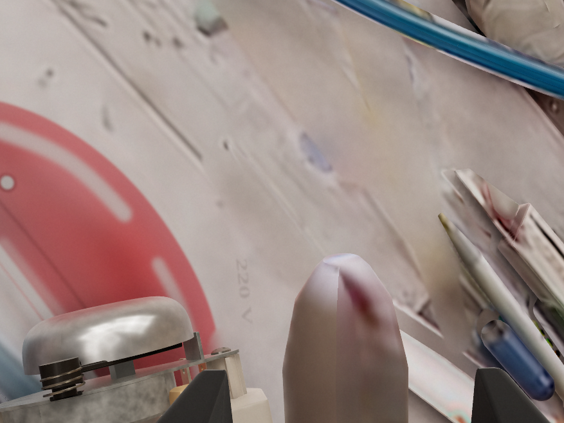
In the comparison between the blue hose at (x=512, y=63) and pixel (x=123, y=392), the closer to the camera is pixel (x=123, y=392).
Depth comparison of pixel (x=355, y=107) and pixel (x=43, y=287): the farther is pixel (x=355, y=107).
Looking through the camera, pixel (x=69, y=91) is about 273 mm away.
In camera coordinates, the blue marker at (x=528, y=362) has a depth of 311 mm.
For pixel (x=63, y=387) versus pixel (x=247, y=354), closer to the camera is pixel (x=63, y=387).
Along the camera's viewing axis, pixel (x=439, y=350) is 311 mm out.
